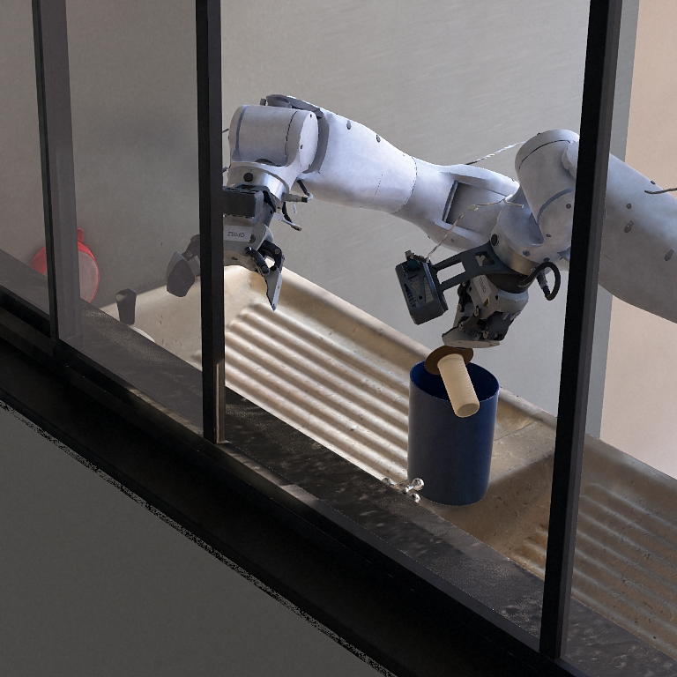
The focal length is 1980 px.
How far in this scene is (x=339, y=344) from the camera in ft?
8.844

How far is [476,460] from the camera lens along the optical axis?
226.1cm

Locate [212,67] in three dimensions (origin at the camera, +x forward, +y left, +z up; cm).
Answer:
(159.7, 10.2, 21.9)

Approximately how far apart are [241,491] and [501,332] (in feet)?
1.523

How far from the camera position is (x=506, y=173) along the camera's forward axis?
3221 mm

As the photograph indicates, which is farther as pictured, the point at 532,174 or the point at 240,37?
the point at 240,37

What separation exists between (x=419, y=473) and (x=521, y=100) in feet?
3.469

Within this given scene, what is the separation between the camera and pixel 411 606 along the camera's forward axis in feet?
5.256

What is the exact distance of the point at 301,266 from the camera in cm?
299.5

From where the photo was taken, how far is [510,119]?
10.431 ft

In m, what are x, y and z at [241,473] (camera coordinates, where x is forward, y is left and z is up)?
(1.739, 0.086, -0.119)

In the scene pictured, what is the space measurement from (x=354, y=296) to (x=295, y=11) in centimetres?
50.7

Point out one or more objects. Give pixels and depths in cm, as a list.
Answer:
- beige flanged pipe (465,397): 214.7 cm

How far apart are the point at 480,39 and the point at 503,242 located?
1.092 m

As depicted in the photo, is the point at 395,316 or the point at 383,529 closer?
the point at 383,529

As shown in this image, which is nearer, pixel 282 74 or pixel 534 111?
pixel 282 74

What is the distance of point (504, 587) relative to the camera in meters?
1.627

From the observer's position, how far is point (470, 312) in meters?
2.149
